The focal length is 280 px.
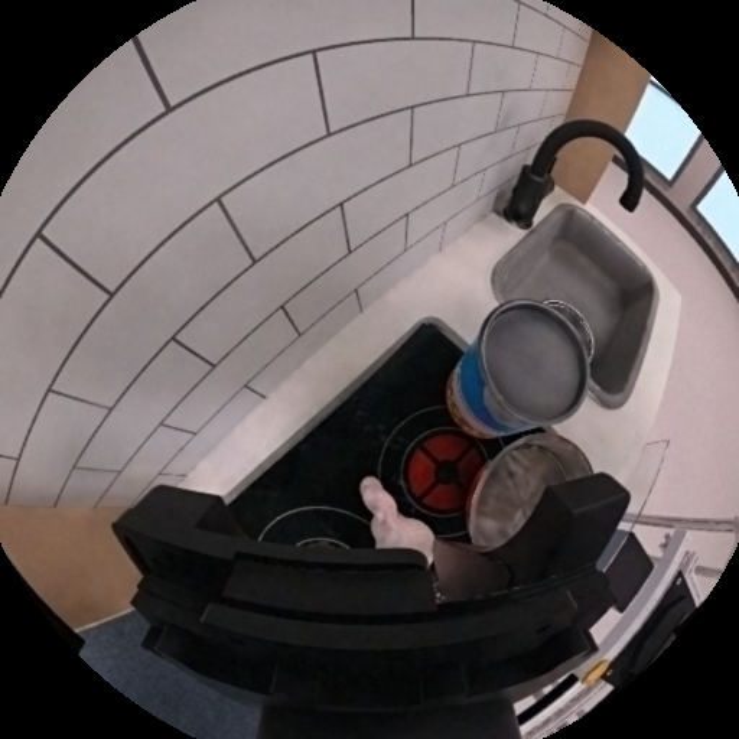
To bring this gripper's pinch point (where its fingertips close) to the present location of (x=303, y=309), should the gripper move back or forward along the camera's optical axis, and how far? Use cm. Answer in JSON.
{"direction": "forward", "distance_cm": 2.7}

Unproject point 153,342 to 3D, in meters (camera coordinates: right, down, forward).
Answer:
(-0.090, -0.011, 0.093)

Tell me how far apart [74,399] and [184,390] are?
6.2 cm

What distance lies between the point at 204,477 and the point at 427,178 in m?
0.270

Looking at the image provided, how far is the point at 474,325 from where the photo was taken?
0.700ft

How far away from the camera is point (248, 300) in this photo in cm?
12.3

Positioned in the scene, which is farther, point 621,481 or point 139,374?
point 621,481

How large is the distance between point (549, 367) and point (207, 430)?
8.37 inches

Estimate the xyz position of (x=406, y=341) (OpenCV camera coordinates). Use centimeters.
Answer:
(2.7, -2.1, 20.8)

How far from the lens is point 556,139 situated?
0.142m

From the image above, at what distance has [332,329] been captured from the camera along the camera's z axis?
0.682 ft

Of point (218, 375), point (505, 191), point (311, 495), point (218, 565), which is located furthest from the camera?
point (505, 191)

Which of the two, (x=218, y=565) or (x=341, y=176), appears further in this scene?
(x=341, y=176)

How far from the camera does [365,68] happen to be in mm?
62

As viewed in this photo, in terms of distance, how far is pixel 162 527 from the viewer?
3.4 cm

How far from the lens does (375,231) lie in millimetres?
155

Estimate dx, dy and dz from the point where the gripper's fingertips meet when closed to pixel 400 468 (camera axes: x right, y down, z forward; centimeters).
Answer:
(1.4, -3.3, 4.4)

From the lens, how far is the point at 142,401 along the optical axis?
106mm

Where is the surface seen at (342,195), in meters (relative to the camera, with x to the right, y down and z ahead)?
(-0.013, -0.082, 0.114)

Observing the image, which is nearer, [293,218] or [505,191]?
[293,218]

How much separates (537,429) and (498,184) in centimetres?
23.2

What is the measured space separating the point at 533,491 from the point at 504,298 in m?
0.156

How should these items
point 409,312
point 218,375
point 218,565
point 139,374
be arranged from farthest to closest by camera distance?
point 409,312, point 218,375, point 139,374, point 218,565

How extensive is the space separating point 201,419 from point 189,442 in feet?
0.081

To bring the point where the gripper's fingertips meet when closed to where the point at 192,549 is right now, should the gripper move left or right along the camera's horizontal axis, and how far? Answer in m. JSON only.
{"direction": "left", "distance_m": 0.034}

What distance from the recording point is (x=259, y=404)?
0.668 feet

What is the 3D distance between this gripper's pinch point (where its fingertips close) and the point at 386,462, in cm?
5.9
